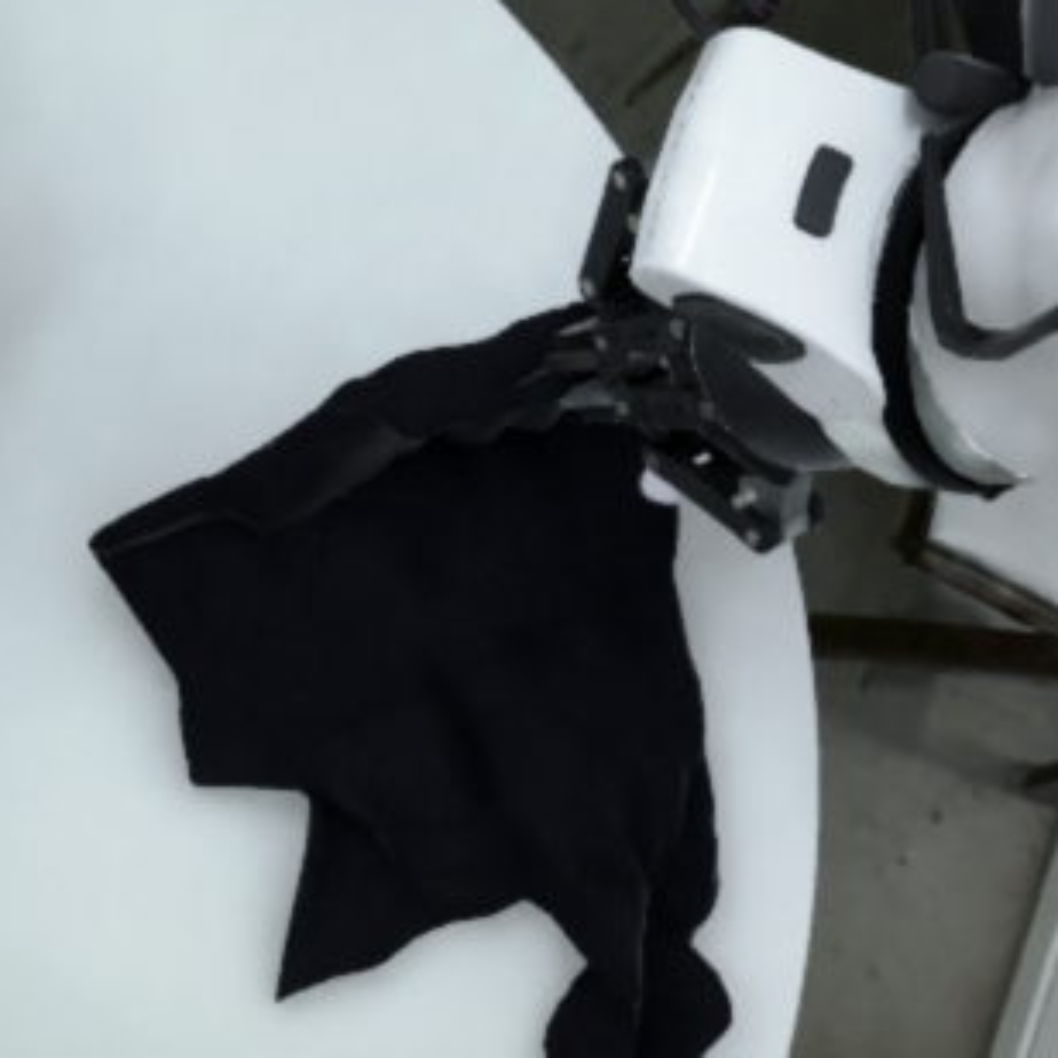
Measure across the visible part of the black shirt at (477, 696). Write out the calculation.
Physical size ≈ 21.2 cm
Edges: (182, 730), (697, 672)
Size in pixels = √((697 - 182)² + (730 - 672)²) = 518 px
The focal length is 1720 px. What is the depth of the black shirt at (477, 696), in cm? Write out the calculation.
Distance from the camera = focal length × physical size / size in pixels = 1720 × 21.2 / 518 = 70.4 cm
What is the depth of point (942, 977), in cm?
164.5
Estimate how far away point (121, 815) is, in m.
0.653
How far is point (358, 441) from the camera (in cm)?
59.1
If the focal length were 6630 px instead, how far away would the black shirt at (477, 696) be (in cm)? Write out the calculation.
Distance from the camera = focal length × physical size / size in pixels = 6630 × 21.2 / 518 = 271.3 cm
